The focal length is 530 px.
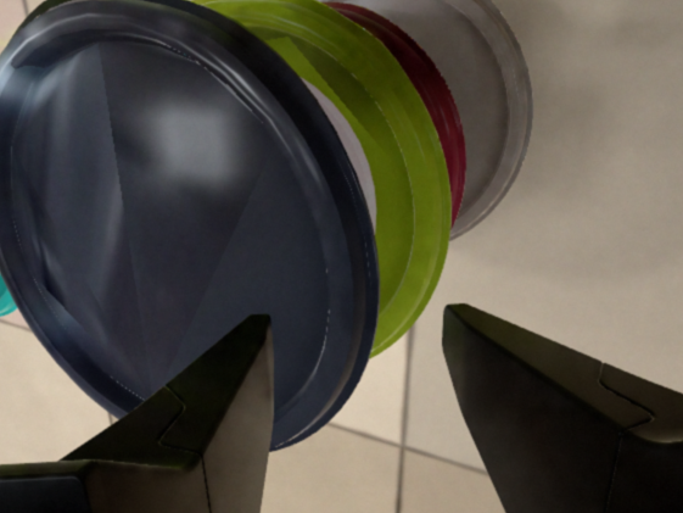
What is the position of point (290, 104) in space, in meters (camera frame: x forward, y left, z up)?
(0.110, 0.011, 0.031)

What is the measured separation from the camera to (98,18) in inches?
4.65

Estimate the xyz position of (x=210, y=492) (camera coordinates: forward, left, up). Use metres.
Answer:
(0.058, 0.015, -0.026)

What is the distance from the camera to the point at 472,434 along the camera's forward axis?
3.76 inches

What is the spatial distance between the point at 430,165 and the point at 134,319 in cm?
10.2

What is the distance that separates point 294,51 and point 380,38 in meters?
0.055

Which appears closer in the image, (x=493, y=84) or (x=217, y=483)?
(x=217, y=483)

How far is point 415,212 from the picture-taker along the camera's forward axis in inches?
6.63

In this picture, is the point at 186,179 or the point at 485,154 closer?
the point at 186,179

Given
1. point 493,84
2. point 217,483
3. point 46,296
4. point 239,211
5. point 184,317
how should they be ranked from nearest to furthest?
point 217,483
point 239,211
point 184,317
point 46,296
point 493,84

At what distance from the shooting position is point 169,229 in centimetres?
14.2

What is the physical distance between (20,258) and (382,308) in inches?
4.92

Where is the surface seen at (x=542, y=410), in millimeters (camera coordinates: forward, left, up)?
(73, -26, -20)

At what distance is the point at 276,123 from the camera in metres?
0.110

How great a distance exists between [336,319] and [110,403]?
3.81 inches

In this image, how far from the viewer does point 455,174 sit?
8.78 inches

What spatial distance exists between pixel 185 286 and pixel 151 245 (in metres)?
0.015

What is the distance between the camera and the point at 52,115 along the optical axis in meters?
0.143

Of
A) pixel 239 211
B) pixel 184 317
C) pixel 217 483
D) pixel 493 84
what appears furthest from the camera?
pixel 493 84

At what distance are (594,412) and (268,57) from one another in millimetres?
89

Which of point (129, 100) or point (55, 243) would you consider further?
point (55, 243)

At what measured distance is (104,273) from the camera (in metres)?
0.159

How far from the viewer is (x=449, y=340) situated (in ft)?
0.343
